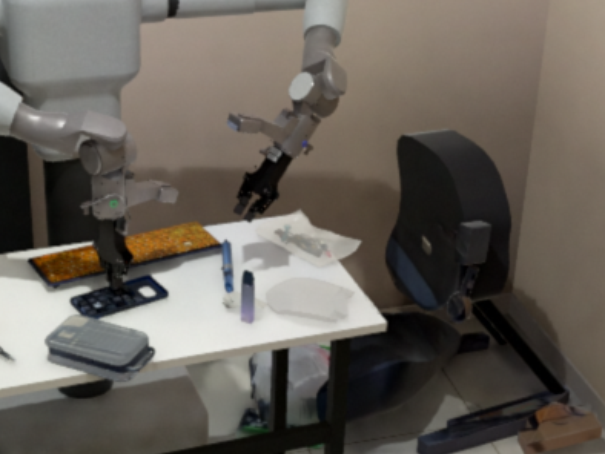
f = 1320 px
### What distance is the translucent grey case located at (115, 361) from the camera at, in centimeters? Reply in plain English.
Looks like 223 centimetres.

### What is the true 3D distance from the black equipment located at (429, 258) to point (485, 187), in centimeters? Reply in plain English.
Roughly 26 centimetres.

### camera to the black equipment located at (429, 258) longer than camera to point (25, 293)?
yes

### How much is the distance from the translucent grey case located at (115, 361) to the orange keyboard circuit board located at (195, 235), in centimeters? Reply in plain English.
That's roughly 50 centimetres.

### Point (115, 276) or point (449, 224), farther from camera? Reply in plain English.
I think point (449, 224).

### What's the depth of the orange keyboard circuit board located at (195, 235) in this frame, in centimeters? Reply in plain English.
268 centimetres or so.

